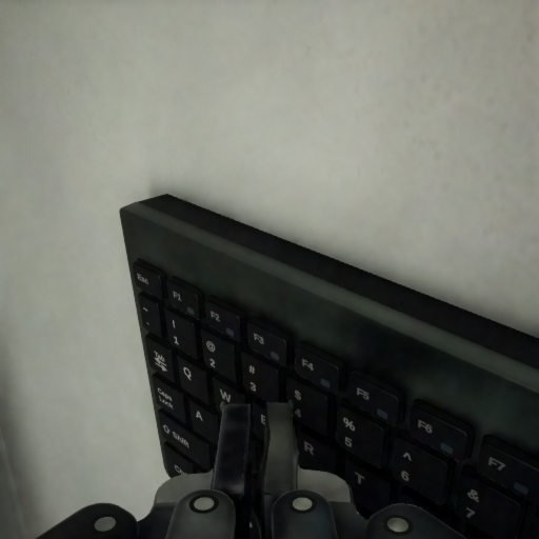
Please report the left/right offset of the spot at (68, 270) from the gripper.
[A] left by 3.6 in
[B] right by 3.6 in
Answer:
A
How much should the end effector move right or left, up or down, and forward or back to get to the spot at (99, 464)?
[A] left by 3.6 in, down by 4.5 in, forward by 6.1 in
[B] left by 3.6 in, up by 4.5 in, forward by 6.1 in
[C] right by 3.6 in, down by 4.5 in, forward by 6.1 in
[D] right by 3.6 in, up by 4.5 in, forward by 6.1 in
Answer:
A
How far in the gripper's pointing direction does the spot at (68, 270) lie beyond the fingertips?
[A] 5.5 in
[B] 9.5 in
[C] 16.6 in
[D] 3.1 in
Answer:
A
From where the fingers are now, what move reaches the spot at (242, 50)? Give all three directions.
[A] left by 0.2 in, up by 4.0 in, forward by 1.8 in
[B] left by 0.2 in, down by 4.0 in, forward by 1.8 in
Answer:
A
